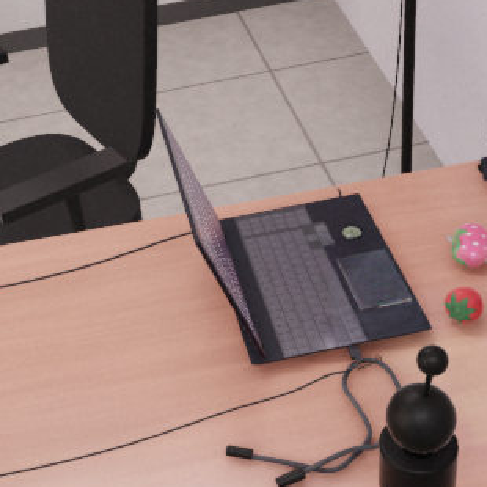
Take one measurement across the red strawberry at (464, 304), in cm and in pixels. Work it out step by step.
True size ~ 5.2 cm
Endpoints: (444, 304), (483, 304)
Size in pixels = 483 - 444 = 39 px
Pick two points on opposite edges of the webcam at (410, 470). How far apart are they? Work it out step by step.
True size ~ 7.4 cm
Endpoints: (378, 469), (456, 472)
Size in pixels = sqrt((456 - 378)**2 + (472 - 469)**2) = 78 px
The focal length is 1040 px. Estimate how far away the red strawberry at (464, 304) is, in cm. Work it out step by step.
Depth = focal length * true size / size in pixels = 1040 * 5.2 / 39 = 138.7 cm
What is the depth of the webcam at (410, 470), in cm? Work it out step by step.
Depth = focal length * true size / size in pixels = 1040 * 7.4 / 78 = 98.7 cm
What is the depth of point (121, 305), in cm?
158.1
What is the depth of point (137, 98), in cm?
205.2
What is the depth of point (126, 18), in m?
2.004
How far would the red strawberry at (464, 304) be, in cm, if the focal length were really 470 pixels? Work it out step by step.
Depth = focal length * true size / size in pixels = 470 * 5.2 / 39 = 62.7 cm
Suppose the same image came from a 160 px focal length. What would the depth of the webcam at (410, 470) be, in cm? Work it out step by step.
Depth = focal length * true size / size in pixels = 160 * 7.4 / 78 = 15.2 cm
